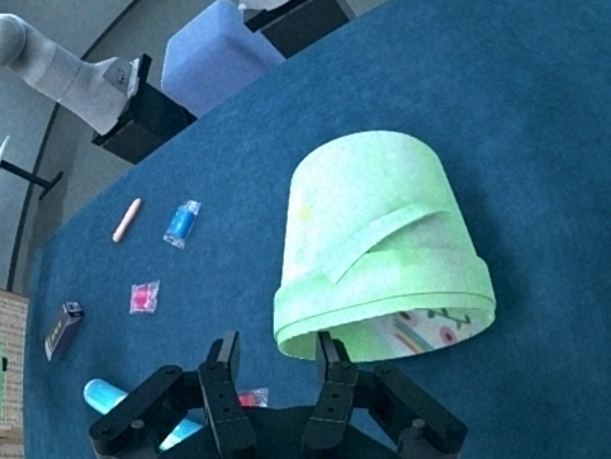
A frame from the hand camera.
**Determine the lateral and vertical displacement of the end effector required to align it with the blue wrapped block at (178, 232) in the tool frame.
[a] 5.3 inches to the left, 0.5 inches up [b] 5.3 inches to the right, 0.5 inches up**
[a]

**How far forward is the blue wrapped block at (178, 232), measured from the fingertips along where the gripper points?
[a] 38.0 inches [b] 6.1 inches [c] 20.6 inches [d] 11.2 inches**
[d]

**Work out how much the end effector should move sideways and vertically to point at the spot at (321, 244).
[a] 0.9 inches to the right, 2.4 inches up [b] 0.9 inches to the left, 2.4 inches down [c] 0.9 inches to the left, 2.4 inches up [d] 0.9 inches to the right, 2.4 inches down**
[a]

**Quick one: fingertip distance to the spot at (370, 140)?
[a] 3.0 inches [b] 5.5 inches [c] 1.6 inches [d] 10.1 inches**
[b]

**Estimate how much forward motion is left before the fingertips draw even with the spot at (321, 244).**
0.3 inches.

